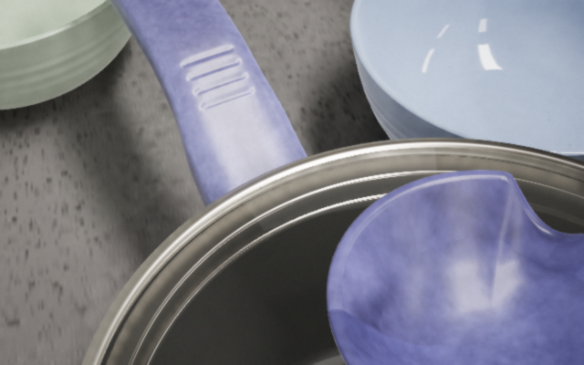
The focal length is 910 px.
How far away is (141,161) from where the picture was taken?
1.208ft

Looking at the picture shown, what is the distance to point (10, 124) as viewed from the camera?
15.14 inches

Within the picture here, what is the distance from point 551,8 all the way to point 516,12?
1.4 cm

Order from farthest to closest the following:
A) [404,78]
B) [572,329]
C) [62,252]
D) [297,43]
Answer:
[297,43] → [404,78] → [62,252] → [572,329]

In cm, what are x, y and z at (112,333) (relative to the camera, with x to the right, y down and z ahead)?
(-4.0, 3.4, 20.3)

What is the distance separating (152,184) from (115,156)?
0.02 meters

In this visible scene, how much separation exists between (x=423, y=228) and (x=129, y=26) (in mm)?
146

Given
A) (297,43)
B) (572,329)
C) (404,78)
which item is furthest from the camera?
(297,43)

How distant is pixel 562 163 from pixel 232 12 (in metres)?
0.24

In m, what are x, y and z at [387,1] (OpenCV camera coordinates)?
(0.039, -0.073, 0.368)

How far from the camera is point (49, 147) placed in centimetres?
37.5

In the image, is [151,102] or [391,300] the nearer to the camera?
[391,300]

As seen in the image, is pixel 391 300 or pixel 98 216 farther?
pixel 98 216

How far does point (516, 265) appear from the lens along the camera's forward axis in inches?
6.91

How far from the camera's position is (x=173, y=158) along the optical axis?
36.9cm

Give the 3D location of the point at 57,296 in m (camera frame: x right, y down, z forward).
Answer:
(-0.083, 0.040, 0.323)

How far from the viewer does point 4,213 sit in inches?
13.77

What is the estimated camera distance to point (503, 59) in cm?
39.3

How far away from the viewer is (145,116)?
386 millimetres

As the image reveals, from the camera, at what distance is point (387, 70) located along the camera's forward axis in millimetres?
372

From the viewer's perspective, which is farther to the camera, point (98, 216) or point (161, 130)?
point (161, 130)

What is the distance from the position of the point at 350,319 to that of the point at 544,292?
0.04 metres

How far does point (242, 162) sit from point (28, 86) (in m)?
0.13
